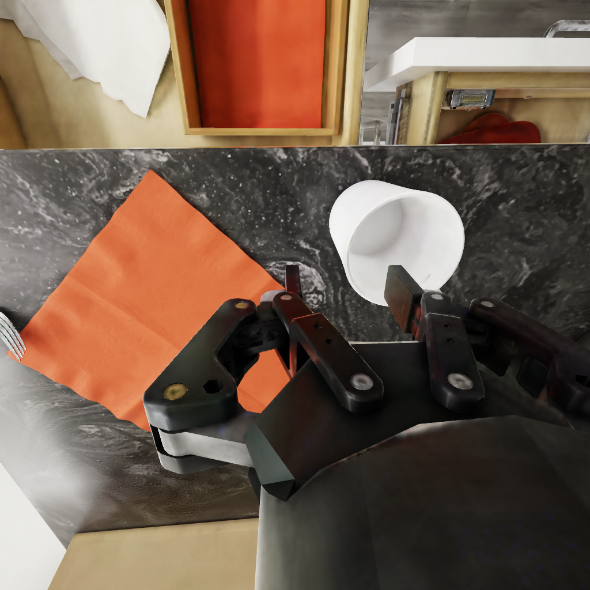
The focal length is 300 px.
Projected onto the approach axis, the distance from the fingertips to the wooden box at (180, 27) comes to 0.195 metres.
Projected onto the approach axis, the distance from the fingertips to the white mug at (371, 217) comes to 0.089 metres.
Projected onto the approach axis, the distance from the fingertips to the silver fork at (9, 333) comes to 0.074 metres.
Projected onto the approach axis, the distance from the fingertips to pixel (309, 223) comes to 0.093 metres.
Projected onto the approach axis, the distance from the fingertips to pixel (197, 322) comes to 0.085 metres.
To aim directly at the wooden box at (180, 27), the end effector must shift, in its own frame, up.
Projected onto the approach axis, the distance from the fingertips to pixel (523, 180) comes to 0.098 metres.
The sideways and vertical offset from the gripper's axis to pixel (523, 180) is 0.163 metres right and 0.042 metres up.
